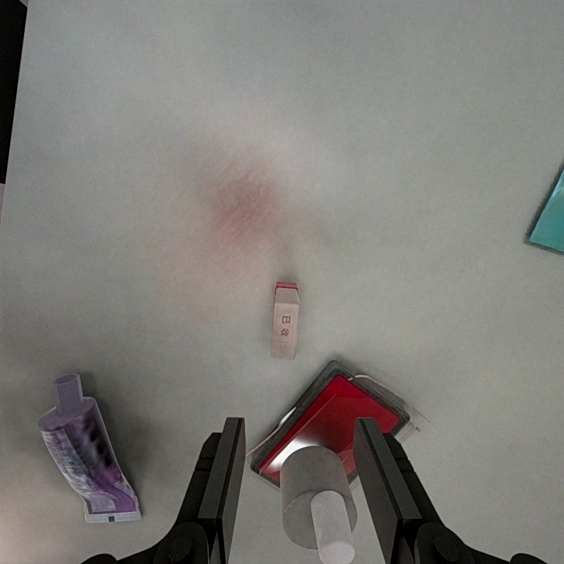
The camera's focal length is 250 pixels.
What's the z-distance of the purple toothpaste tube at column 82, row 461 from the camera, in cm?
20.2 centimeters
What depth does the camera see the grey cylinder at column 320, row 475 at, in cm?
18.3 centimeters
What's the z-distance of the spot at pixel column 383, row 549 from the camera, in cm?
7.7 centimeters
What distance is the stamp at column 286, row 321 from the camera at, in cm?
14.3 centimeters
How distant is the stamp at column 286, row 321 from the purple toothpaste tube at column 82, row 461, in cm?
21.2 centimeters
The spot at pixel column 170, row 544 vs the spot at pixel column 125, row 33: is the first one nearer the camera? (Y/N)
Y
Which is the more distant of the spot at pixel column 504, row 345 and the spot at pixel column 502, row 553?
the spot at pixel column 502, row 553
